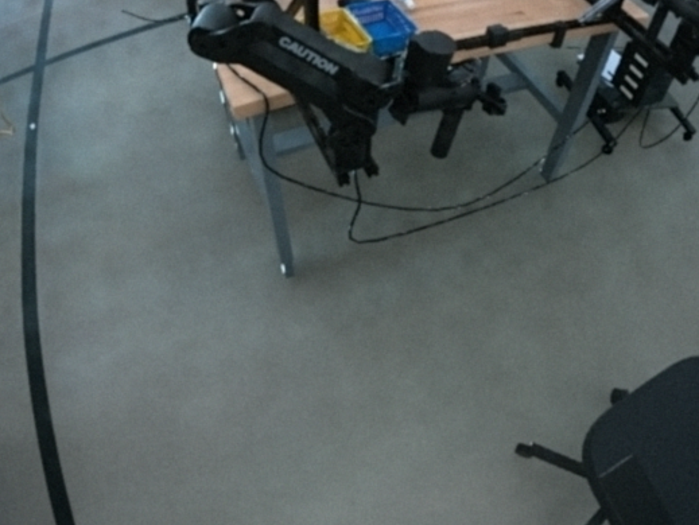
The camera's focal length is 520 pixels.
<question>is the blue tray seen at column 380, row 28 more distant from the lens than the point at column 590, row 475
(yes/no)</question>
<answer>Yes</answer>
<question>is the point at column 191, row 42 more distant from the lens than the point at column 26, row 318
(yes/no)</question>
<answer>No</answer>
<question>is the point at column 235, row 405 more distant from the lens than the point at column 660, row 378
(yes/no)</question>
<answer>Yes</answer>
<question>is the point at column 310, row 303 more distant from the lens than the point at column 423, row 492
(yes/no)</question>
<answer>Yes</answer>
